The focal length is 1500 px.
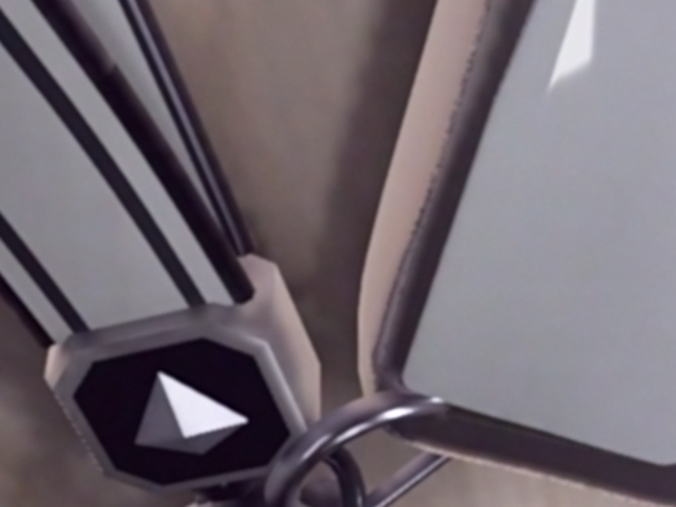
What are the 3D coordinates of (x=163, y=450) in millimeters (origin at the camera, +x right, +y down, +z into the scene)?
(-13, 15, 112)

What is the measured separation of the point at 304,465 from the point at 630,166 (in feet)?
0.113

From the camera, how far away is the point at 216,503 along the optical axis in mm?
123

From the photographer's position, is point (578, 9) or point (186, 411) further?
point (186, 411)

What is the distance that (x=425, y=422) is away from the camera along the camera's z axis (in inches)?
4.43

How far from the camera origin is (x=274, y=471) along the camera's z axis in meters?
0.113

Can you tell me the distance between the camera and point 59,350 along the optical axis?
0.107 m

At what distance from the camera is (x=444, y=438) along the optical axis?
114 mm

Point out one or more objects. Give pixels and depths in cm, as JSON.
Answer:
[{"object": "key fob keychain", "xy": [630, 187], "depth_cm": 9.4}]

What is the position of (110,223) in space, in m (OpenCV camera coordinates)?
(-0.015, -0.002, 0.096)

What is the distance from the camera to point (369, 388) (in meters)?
0.111

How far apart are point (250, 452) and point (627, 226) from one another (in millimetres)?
34

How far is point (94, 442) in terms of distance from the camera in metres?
0.112

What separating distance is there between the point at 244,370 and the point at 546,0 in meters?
0.037

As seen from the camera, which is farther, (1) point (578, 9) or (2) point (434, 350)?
(2) point (434, 350)

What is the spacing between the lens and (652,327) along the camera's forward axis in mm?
103
